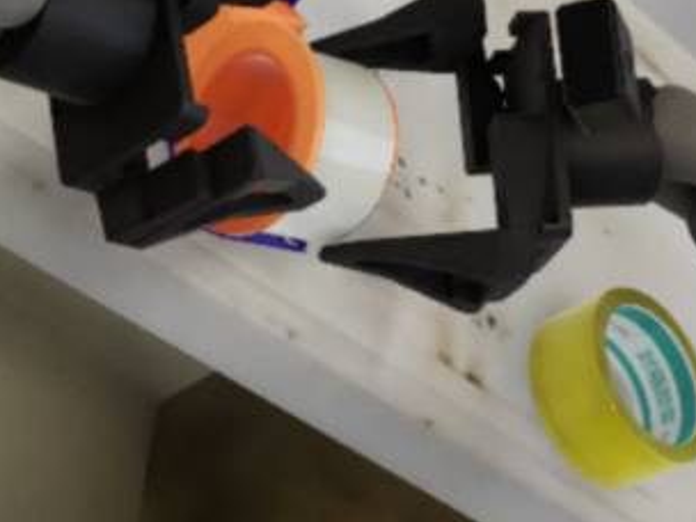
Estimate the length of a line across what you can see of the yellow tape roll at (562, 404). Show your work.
True span ≈ 9.3 cm
Edge pixels: (585, 302), (654, 476)
Span in pixels = √((654 - 585)² + (476 - 302)²) = 187 px
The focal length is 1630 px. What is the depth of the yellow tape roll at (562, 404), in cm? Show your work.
Depth = focal length · true span / span in pixels = 1630 · 9.3 / 187 = 81.1 cm
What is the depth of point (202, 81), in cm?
69.8
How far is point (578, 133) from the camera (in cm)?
68.6
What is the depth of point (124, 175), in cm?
58.7
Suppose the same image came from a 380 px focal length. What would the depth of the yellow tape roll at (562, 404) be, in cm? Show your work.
Depth = focal length · true span / span in pixels = 380 · 9.3 / 187 = 18.9 cm
